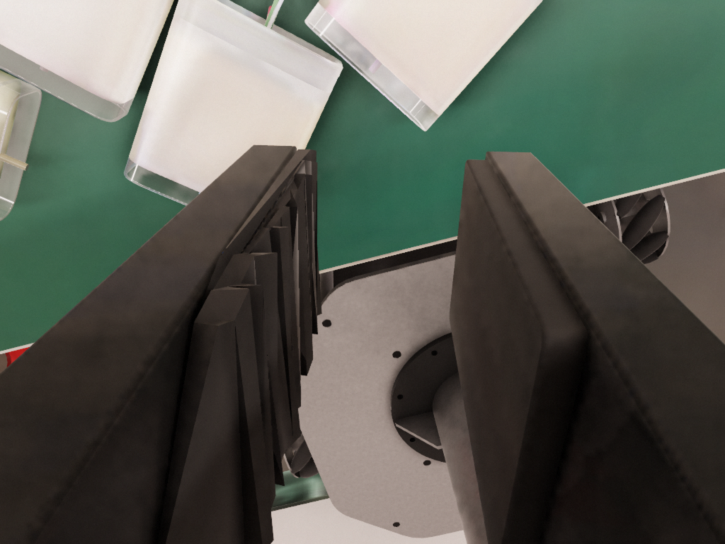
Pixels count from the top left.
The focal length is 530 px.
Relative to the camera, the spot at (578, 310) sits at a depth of 1.5 in.
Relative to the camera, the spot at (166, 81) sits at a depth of 5.1 in.
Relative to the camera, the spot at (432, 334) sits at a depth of 28.4 in.
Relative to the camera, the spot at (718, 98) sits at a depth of 6.2 in.
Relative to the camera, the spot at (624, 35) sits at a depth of 5.8 in.
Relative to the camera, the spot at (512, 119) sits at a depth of 6.2 in.
